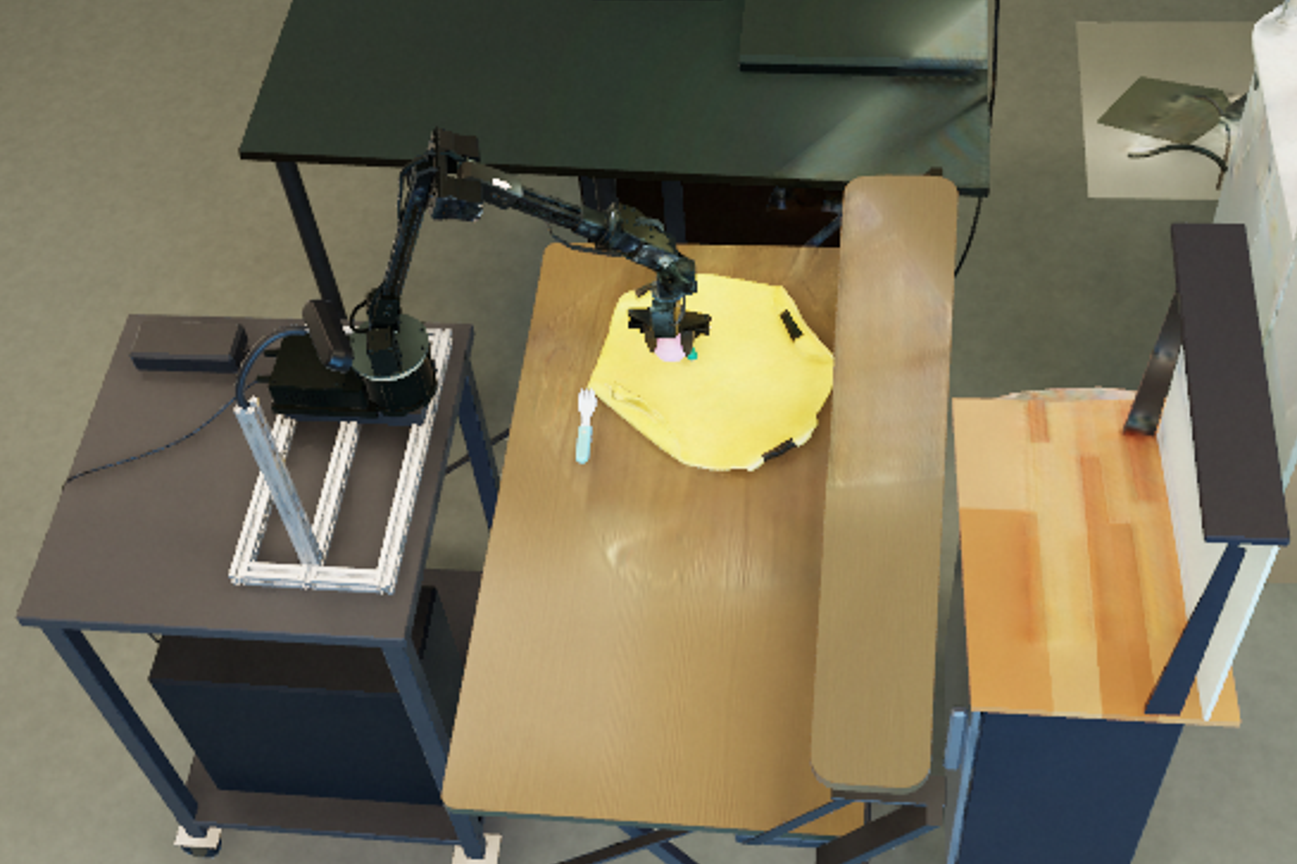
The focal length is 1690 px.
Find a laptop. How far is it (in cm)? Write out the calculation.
Pixel: (831, 29)
Edges: (744, 11), (987, 14)
Size in the image = sqrt((987 - 744)^2 + (14 - 11)^2) = 243 px
True size: about 36.3 cm
Depth = focal length * true size / size in the image = 1690 * 36.3 / 243 = 252.5 cm
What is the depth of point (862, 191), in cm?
208.0
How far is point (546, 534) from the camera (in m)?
1.978
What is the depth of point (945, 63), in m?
2.479
